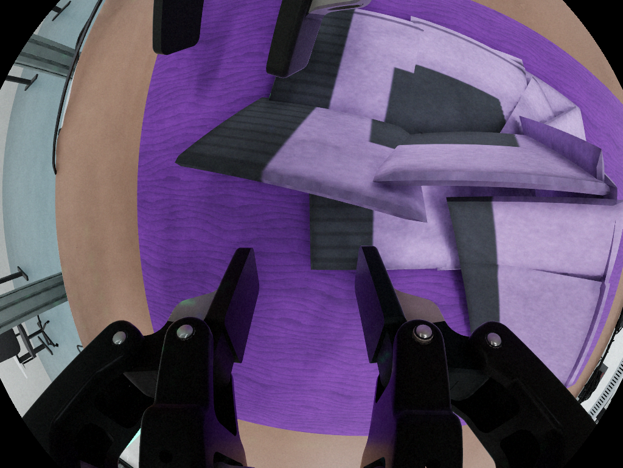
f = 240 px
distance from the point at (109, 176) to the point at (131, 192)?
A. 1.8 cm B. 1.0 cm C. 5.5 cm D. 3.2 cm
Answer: C
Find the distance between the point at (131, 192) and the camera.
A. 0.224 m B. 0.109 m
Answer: A
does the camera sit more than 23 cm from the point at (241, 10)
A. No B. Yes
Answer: A
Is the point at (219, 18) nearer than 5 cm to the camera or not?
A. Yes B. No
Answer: B
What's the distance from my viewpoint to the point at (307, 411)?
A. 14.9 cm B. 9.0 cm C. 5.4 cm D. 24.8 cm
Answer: A
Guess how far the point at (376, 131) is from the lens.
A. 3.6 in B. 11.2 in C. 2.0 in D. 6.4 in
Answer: A
